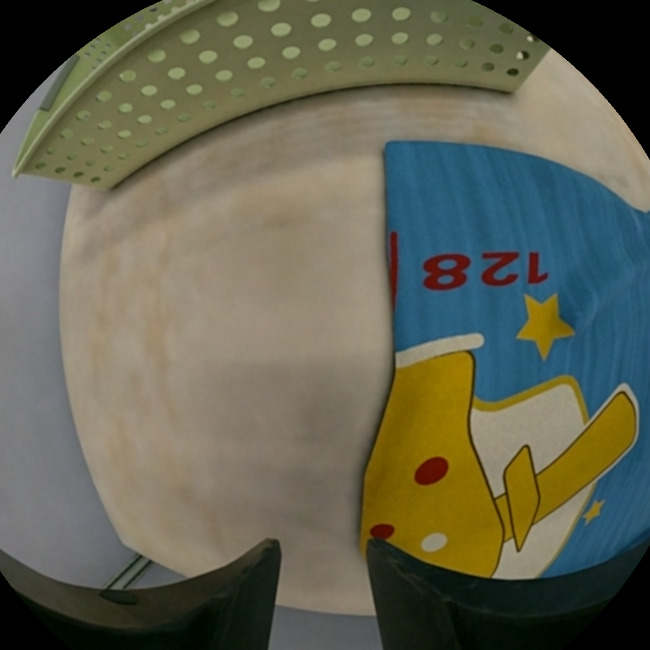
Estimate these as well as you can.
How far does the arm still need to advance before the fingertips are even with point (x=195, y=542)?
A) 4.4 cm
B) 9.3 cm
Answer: A) 4.4 cm
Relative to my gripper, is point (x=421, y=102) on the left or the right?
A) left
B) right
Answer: B) right
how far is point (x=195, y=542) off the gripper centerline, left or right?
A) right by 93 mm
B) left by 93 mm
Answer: B) left by 93 mm
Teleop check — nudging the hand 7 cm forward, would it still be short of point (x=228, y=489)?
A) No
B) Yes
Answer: A) No
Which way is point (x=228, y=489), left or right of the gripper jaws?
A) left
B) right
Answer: A) left
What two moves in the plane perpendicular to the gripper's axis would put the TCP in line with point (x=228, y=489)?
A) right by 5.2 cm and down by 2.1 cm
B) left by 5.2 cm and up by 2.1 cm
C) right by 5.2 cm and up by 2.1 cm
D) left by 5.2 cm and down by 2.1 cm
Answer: D) left by 5.2 cm and down by 2.1 cm
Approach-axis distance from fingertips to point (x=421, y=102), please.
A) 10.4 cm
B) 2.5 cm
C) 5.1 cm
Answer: C) 5.1 cm
